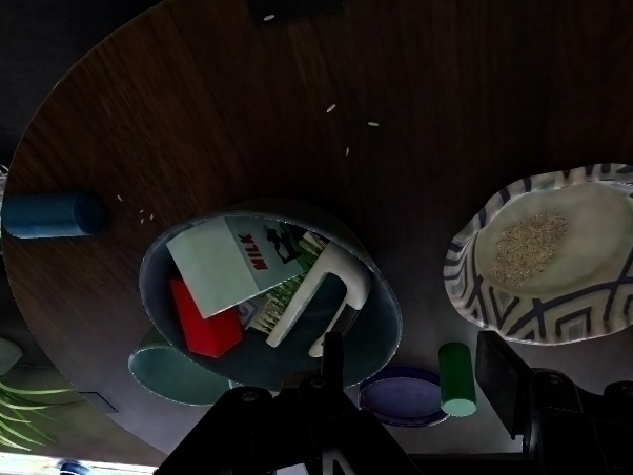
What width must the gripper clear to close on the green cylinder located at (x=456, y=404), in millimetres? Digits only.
28
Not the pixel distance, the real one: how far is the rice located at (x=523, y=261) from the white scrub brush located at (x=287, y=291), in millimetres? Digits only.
174
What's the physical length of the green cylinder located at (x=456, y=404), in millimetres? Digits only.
63
